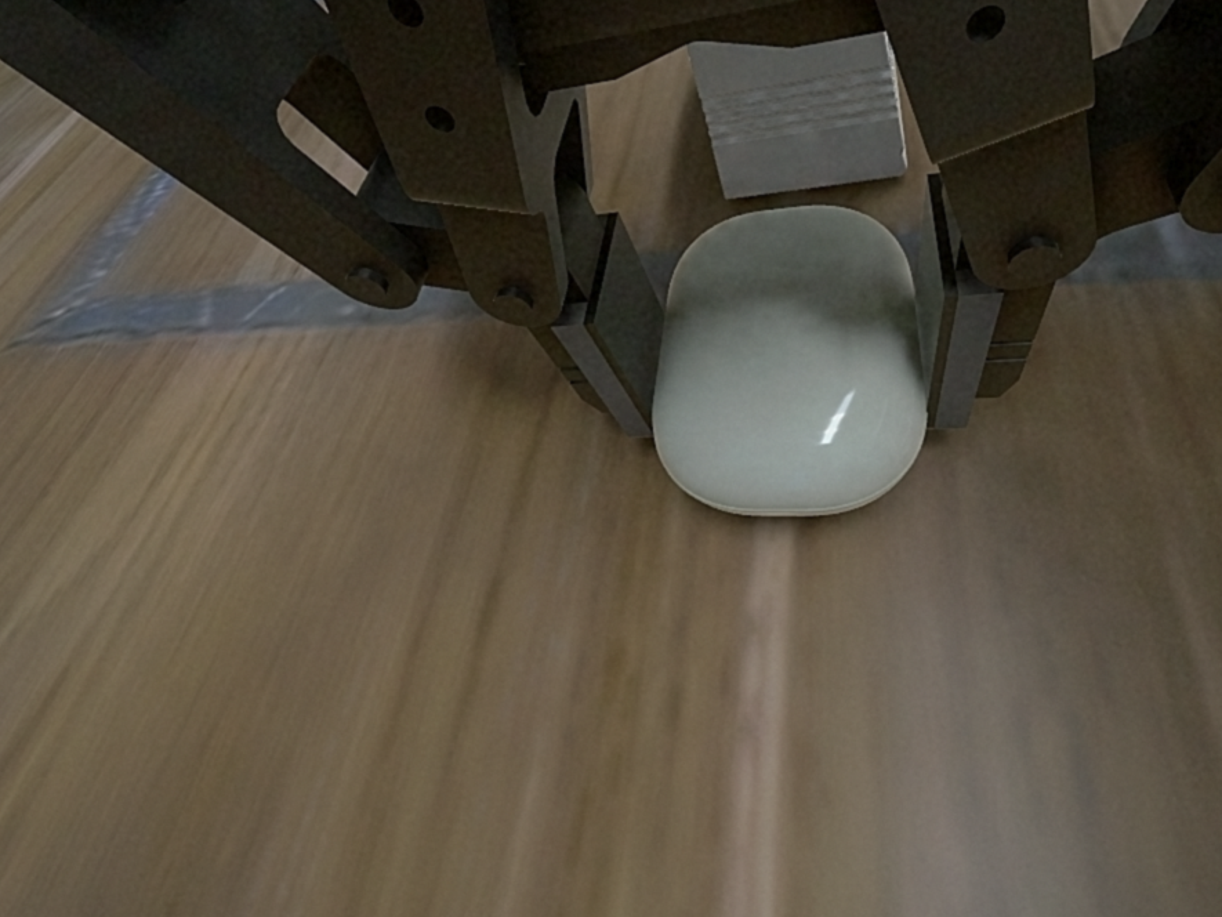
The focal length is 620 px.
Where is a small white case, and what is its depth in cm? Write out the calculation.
Position in the image: (829, 369)
Endpoints: (655, 376), (919, 349)
Apparent span = √((919 − 655)² + (376 − 349)²) = 265 px
True span ≈ 4.3 cm
Depth = focal length × true span ÷ apparent span = 620 × 4.3 ÷ 265 = 10.1 cm
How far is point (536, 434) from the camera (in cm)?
13.8
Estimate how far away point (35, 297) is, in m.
0.218
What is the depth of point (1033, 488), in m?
0.108
